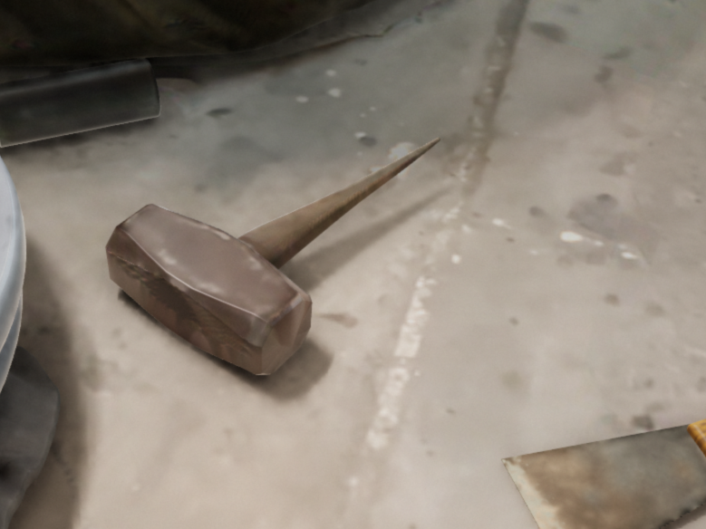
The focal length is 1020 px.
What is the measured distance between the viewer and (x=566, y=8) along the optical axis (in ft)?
2.368

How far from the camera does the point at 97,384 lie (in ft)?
1.520

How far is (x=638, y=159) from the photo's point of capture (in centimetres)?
60.7

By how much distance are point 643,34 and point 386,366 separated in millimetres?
356

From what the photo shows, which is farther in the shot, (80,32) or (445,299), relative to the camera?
(80,32)

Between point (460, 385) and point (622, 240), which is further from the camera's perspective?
point (622, 240)

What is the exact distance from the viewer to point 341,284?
20.37 inches

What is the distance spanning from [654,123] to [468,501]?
30.8 cm

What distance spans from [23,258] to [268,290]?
4.15 inches

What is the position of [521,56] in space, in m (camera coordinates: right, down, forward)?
(0.112, -0.138, 0.675)

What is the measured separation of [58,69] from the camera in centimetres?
62.7

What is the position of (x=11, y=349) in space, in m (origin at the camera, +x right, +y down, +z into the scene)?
(-0.137, 0.034, 0.412)

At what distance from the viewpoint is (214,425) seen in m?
0.452

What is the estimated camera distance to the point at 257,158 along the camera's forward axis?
0.582 metres

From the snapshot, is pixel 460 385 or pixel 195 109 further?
pixel 195 109

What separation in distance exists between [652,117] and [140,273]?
13.59 inches

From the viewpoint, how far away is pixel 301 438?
45.0cm

